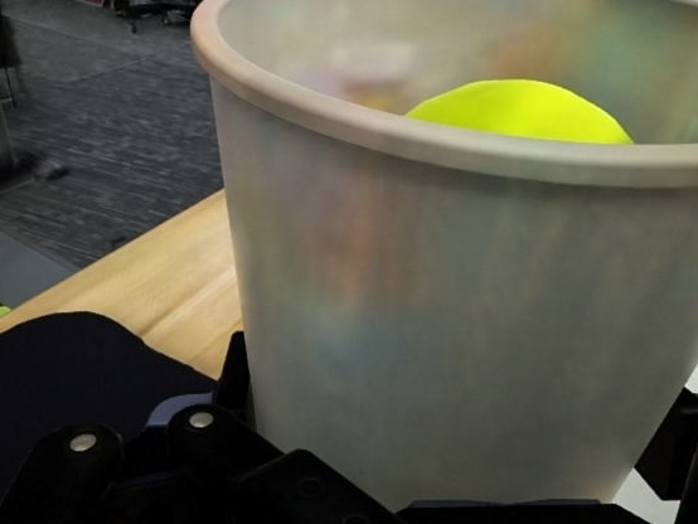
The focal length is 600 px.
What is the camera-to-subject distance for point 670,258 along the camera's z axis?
0.221ft

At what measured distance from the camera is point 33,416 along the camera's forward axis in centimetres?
22.9

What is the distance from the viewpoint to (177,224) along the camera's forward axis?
36.7 cm

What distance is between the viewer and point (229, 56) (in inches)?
2.86

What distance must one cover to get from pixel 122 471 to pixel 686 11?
0.131m

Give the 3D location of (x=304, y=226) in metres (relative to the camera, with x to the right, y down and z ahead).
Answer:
(-0.006, -0.005, 0.076)

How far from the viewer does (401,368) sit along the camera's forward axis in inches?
3.20

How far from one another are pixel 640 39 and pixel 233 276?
0.811 ft

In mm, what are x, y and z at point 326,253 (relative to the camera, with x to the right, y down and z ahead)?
(-3, -1, 76)

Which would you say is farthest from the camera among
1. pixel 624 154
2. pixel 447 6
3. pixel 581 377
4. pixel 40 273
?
pixel 40 273

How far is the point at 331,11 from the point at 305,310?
0.242 feet

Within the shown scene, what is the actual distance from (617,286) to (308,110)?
4.0cm

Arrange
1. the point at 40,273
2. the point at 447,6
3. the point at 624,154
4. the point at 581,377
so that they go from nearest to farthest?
the point at 624,154, the point at 581,377, the point at 447,6, the point at 40,273

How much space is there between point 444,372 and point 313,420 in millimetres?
30

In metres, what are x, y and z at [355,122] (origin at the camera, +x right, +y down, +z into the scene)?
(0.001, -0.014, 0.060)

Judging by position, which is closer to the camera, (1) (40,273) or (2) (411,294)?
(2) (411,294)

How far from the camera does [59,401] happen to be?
0.232 m

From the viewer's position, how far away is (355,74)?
0.138 metres

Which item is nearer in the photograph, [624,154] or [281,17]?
[624,154]

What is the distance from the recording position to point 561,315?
0.071 metres

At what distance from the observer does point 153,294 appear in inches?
12.28

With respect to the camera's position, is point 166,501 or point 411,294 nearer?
point 411,294
